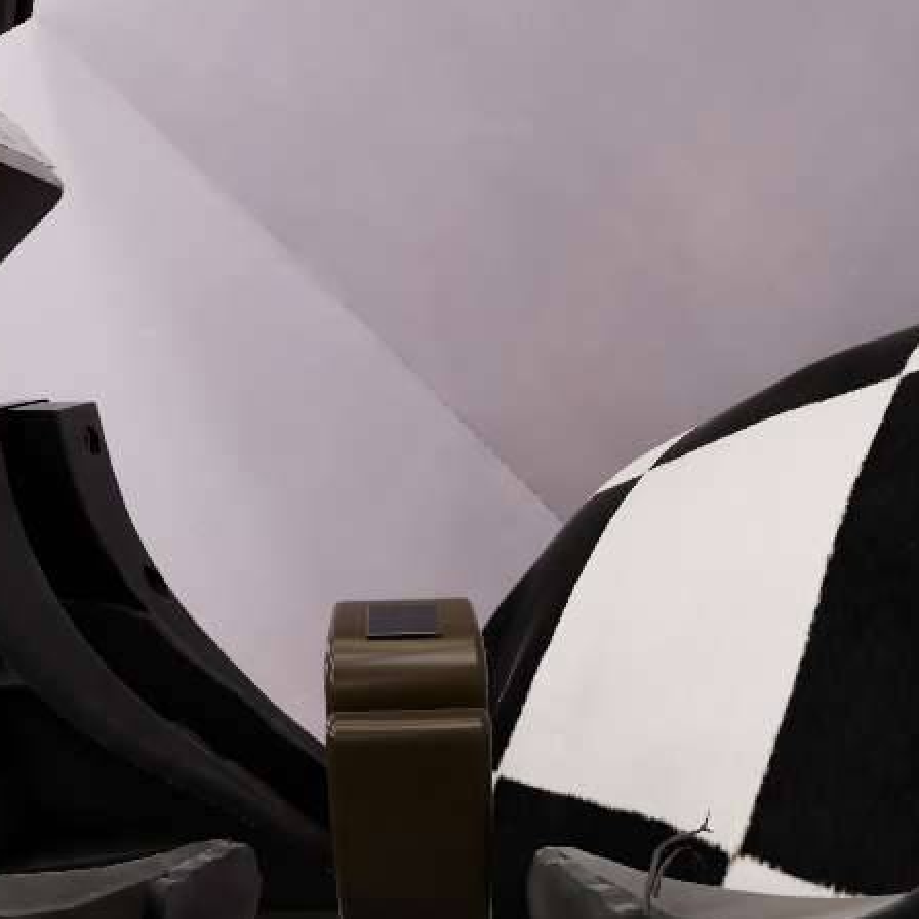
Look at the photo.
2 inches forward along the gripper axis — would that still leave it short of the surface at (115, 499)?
yes
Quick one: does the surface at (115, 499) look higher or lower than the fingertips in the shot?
higher
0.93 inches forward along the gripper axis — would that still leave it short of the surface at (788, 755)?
yes
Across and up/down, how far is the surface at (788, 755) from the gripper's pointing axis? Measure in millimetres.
right: 91; down: 34
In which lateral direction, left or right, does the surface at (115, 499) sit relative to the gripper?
left
